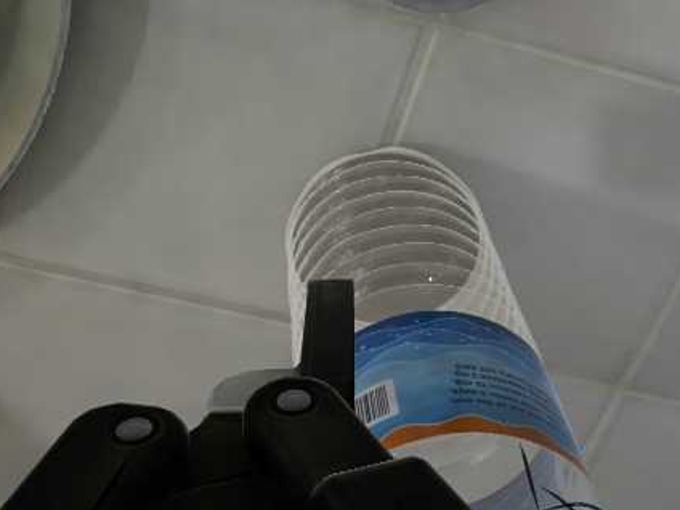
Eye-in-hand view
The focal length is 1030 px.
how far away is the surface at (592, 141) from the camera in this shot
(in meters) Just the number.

0.325

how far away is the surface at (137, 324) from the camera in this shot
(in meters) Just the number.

0.347

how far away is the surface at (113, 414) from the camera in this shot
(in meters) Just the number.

0.120

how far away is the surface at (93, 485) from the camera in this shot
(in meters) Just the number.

0.108

